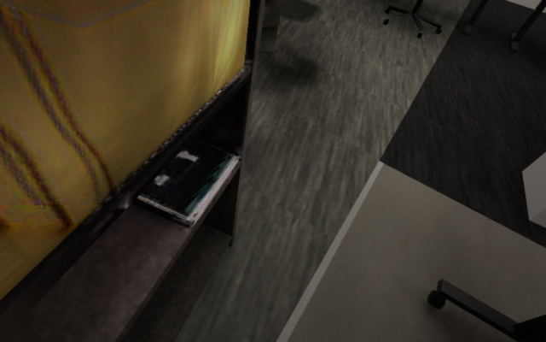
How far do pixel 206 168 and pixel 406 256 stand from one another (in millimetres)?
928

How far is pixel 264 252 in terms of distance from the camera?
1094 millimetres

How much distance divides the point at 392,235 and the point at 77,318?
1129 millimetres

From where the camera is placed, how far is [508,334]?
3.115 feet

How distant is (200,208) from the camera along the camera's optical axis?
0.603 m

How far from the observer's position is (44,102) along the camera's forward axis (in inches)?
8.30

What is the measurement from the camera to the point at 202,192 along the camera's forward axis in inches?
25.05

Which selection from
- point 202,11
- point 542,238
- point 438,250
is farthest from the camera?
point 542,238

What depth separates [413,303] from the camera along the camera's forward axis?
41.49 inches

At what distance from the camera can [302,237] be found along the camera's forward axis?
3.822ft

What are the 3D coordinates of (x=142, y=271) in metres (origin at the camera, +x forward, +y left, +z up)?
(0.526, 0.234, -0.180)

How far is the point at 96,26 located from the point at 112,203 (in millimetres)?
176

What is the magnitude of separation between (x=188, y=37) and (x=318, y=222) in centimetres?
99.8

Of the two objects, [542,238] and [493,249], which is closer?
[493,249]

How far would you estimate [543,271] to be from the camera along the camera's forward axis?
48.98 inches

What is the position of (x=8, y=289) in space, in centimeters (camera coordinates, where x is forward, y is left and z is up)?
(24.3, 21.9, -9.8)

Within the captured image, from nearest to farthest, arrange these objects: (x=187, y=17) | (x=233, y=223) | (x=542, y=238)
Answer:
(x=187, y=17) → (x=233, y=223) → (x=542, y=238)

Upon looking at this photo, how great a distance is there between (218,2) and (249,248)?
87.8 centimetres

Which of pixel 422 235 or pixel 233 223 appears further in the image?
pixel 422 235

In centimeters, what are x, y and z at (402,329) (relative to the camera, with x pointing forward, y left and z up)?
(98.7, -43.7, -53.5)

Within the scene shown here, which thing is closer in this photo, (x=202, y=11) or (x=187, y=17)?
(x=187, y=17)

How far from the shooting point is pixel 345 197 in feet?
4.413

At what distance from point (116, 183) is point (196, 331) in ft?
2.413
